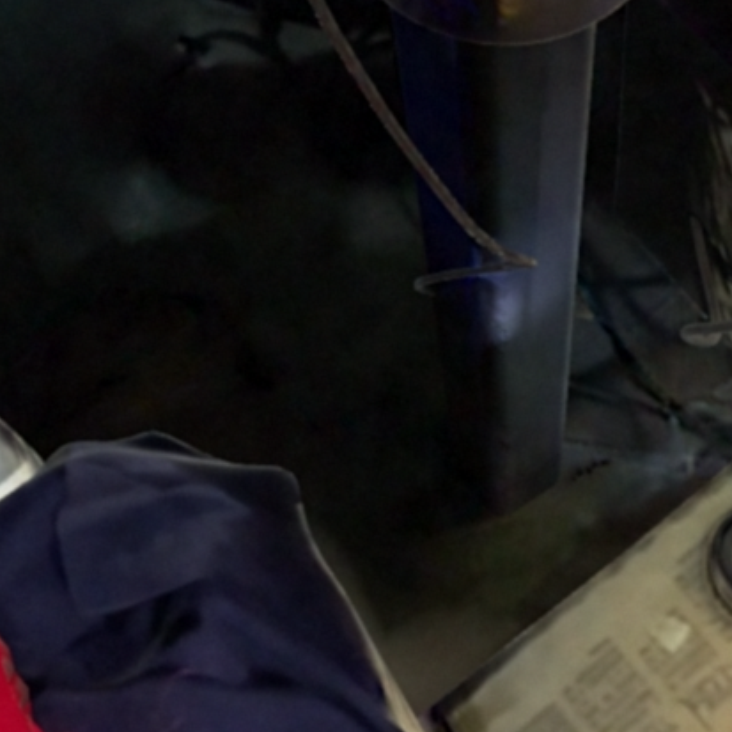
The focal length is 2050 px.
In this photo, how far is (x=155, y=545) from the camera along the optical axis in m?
0.751

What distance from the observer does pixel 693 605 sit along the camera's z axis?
2.822 feet

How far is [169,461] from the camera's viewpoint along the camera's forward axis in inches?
31.08

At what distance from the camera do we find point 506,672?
0.858 metres

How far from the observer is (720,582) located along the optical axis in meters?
0.849
